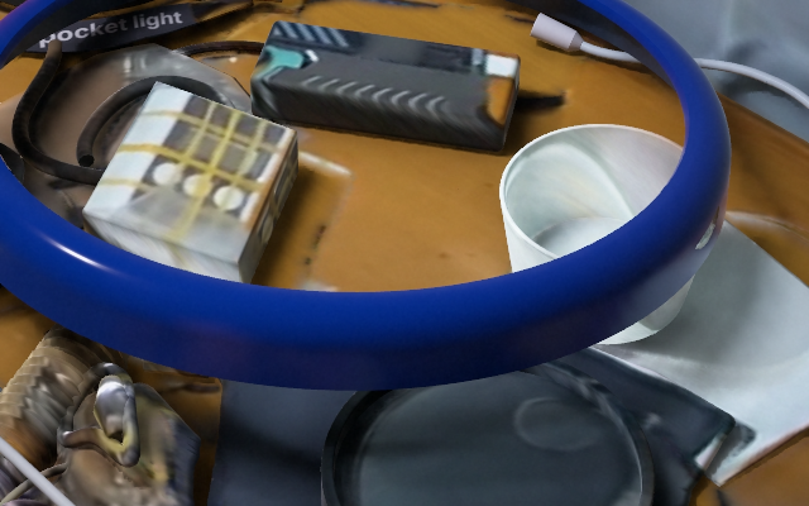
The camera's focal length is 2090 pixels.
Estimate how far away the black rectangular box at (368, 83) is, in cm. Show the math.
Real size ≈ 9.0 cm
Endpoints: (254, 67), (514, 104)
Apparent size = √((514 − 254)² + (104 − 67)²) = 263 px
Depth = focal length × real size ÷ apparent size = 2090 × 9.0 ÷ 263 = 71.5 cm
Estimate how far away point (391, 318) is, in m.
0.56
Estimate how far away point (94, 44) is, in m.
0.74
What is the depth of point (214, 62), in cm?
74.2
